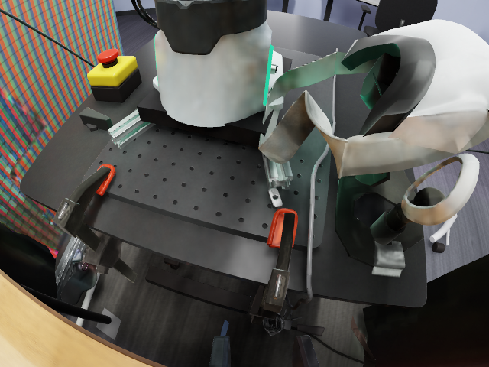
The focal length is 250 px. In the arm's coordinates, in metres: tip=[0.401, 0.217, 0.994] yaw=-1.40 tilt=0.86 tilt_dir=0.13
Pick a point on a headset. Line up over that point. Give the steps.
Headset: pixel (421, 60)
Going straight down, the gripper lands at: (235, 338)
Offset right in the picture ≈ 0.108 m
Offset up in the picture ≈ 0.144 m
Picture right, in the arm's axes = (cos(yaw), sin(yaw)) = (cos(-1.40), sin(-1.40)) = (0.170, -0.985)
Picture up, in the arm's axes = (-sin(yaw), cos(yaw)) = (0.985, 0.170)
Move = offset right × picture right + offset up × picture up = 0.108 × (0.170, -0.985) + 0.144 × (0.985, 0.170) = (0.160, -0.082) m
Goal = tip + move = (0.401, 0.217) + (0.160, -0.082) = (0.561, 0.135) m
Distance to move = √(0.160² + (-0.082)²) = 0.180 m
Lined up before moving (within 0.02 m)? 0.180 ≥ 0.02, so no
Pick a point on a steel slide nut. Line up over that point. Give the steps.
Steel slide nut: pixel (274, 192)
Going straight down, the gripper lands at: (235, 338)
Offset right in the picture ≈ 0.031 m
Offset up in the picture ≈ 0.159 m
Picture right, in the arm's axes = (cos(yaw), sin(yaw)) = (cos(-1.40), sin(-1.40)) = (0.170, -0.985)
Picture up, in the arm's axes = (-sin(yaw), cos(yaw)) = (0.985, 0.170)
Move = offset right × picture right + offset up × picture up = 0.031 × (0.170, -0.985) + 0.159 × (0.985, 0.170) = (0.162, -0.004) m
Goal = tip + move = (0.401, 0.217) + (0.162, -0.004) = (0.563, 0.213) m
Distance to move = √(0.162² + (-0.004)²) = 0.162 m
Lined up before moving (within 0.02 m)? 0.162 ≥ 0.02, so no
